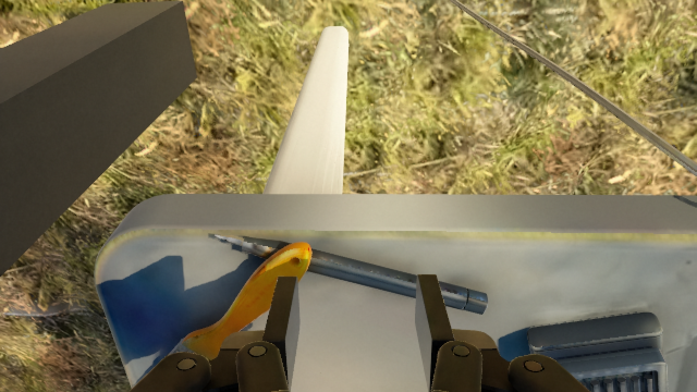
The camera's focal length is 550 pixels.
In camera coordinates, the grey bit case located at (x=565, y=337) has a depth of 28.9 cm.
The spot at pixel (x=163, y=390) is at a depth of 13.5 cm.
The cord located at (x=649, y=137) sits 31.9 cm from the camera.
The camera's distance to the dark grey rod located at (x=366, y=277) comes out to 28.0 cm.
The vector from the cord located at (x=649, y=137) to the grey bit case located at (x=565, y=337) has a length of 12.7 cm.
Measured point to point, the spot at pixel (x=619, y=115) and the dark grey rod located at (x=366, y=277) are 19.6 cm apart.
